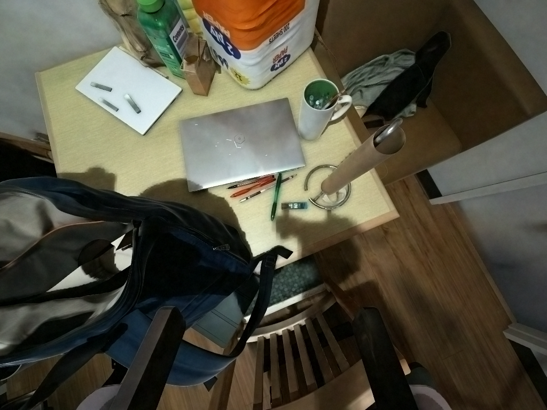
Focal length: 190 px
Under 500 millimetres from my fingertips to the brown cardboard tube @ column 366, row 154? yes
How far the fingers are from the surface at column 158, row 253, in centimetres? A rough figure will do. I'd put it at 25 centimetres.
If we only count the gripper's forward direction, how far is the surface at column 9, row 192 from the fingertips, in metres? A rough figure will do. That'd be 0.13 metres.
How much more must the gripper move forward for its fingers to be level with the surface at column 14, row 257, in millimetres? About 123 millimetres along the axis.
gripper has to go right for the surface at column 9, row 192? no
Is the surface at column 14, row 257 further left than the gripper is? yes
